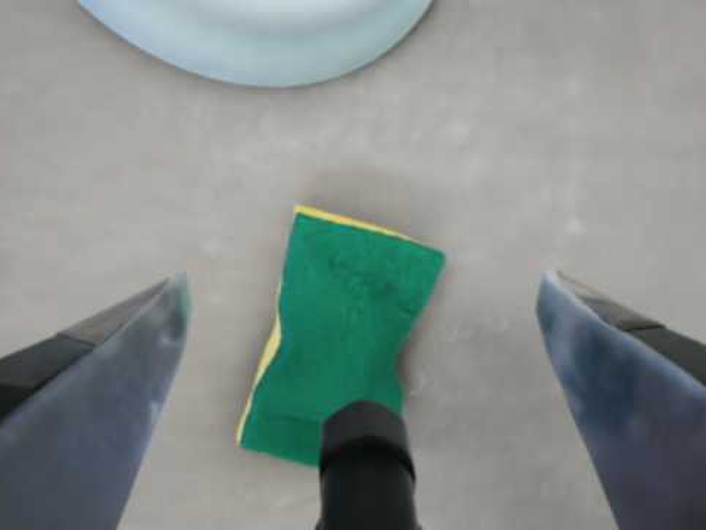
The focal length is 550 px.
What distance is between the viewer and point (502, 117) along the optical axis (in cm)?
27.2

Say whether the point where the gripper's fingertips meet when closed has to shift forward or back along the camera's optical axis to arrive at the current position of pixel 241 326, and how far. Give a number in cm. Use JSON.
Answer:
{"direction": "forward", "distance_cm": 10.2}

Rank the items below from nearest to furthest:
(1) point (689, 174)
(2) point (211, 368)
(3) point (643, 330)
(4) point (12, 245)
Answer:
(3) point (643, 330) → (4) point (12, 245) → (2) point (211, 368) → (1) point (689, 174)

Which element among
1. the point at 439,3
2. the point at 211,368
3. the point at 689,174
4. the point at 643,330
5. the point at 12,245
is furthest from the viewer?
the point at 689,174

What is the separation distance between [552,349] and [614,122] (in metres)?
0.220

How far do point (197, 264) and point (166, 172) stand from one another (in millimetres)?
39

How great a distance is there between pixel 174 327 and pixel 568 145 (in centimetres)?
23.7

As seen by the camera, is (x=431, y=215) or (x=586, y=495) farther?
(x=586, y=495)

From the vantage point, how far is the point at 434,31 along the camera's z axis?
258 mm

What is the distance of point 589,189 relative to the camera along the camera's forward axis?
29.1 centimetres

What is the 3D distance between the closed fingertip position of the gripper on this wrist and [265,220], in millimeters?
114

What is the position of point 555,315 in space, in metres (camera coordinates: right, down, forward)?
(0.045, 0.011, 0.120)

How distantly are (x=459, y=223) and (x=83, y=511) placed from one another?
21.0 cm

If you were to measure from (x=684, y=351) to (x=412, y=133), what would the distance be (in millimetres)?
187

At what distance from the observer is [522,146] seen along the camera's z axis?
0.909 ft

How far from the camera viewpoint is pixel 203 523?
237mm

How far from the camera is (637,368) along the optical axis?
91 millimetres

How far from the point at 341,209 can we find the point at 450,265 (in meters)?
0.062

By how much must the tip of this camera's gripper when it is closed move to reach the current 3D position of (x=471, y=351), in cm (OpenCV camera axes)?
(5.6, 3.6, 13.9)

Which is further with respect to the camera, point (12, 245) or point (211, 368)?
point (211, 368)

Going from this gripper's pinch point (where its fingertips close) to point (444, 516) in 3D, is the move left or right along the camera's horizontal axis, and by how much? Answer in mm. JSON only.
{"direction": "right", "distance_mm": 43}

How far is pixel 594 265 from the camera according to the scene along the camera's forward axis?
0.295 meters

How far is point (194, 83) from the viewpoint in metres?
0.226

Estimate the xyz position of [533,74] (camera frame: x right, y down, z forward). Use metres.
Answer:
(0.092, -0.097, 0.277)

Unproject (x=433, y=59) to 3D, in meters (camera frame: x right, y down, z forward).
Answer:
(0.038, -0.098, 0.259)

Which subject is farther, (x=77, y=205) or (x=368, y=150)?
(x=368, y=150)

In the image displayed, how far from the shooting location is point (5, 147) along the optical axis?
20.7 centimetres
